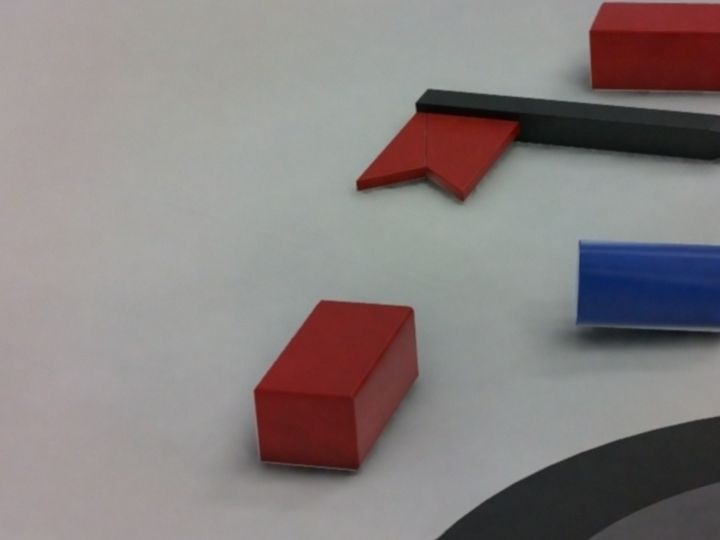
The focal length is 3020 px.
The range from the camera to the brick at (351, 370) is 56.4 cm.
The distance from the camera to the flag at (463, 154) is 68.7 cm.
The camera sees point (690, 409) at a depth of 57.6 cm.
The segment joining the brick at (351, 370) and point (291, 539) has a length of 3.9 cm.
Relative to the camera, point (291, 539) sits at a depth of 54.1 cm.
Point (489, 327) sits 61.5 cm from the camera.
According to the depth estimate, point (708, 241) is 64.5 cm from the camera.
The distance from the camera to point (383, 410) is 57.3 cm.
